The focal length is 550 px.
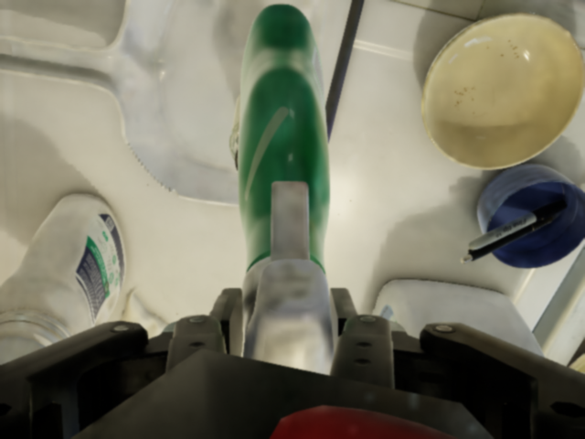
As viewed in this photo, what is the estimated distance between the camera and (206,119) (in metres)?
0.544

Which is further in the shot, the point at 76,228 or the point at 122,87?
the point at 76,228

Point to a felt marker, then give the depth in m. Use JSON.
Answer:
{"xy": [477, 240], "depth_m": 0.546}

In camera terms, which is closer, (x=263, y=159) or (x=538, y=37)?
(x=263, y=159)

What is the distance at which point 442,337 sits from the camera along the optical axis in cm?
13.1

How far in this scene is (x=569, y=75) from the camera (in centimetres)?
49.3

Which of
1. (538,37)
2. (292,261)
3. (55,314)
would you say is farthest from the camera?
(538,37)

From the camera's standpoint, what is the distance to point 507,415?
11.6 cm

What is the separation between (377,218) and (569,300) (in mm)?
374

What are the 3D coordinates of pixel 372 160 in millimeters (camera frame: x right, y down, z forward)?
(84, -62, 573)

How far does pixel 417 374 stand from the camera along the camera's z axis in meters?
0.133

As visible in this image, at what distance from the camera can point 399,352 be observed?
13.5 centimetres

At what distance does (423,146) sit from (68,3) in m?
0.364

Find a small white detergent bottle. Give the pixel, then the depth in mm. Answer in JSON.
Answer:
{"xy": [90, 252], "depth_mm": 531}

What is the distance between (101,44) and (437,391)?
47.7cm

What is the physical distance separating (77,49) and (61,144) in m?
0.127

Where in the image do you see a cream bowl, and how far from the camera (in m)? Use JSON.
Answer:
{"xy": [479, 86], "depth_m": 0.529}

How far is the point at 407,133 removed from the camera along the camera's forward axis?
1.832 feet

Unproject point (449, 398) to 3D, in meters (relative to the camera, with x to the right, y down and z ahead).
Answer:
(0.038, 0.043, 0.131)

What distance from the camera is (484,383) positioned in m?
0.130
